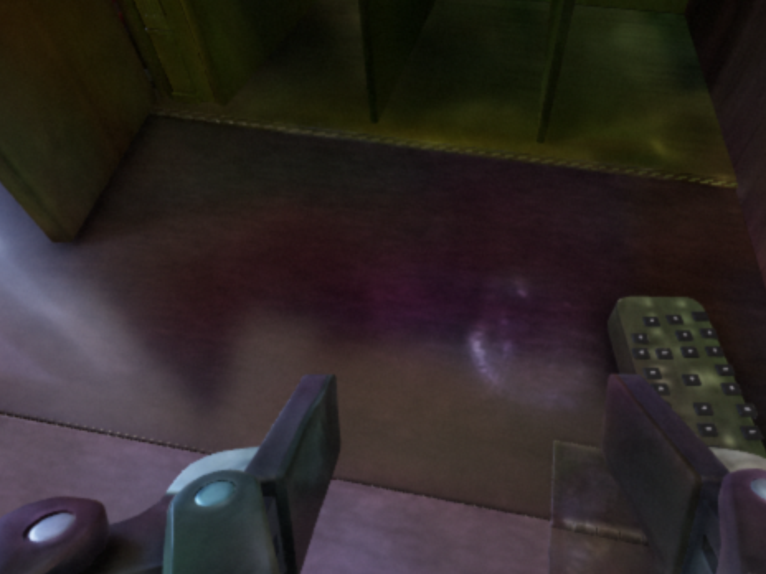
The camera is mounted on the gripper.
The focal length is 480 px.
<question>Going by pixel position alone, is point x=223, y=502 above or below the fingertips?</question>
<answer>below</answer>
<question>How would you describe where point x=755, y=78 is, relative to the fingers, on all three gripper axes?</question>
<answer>right: 193mm; up: 102mm; forward: 228mm</answer>
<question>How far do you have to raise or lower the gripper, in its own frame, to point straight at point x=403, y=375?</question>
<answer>down: 40mm</answer>
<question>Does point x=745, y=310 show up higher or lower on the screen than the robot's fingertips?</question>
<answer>higher</answer>
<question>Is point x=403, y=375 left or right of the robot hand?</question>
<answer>left</answer>
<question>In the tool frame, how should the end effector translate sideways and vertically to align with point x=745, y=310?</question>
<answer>right: 150mm; down: 20mm</answer>
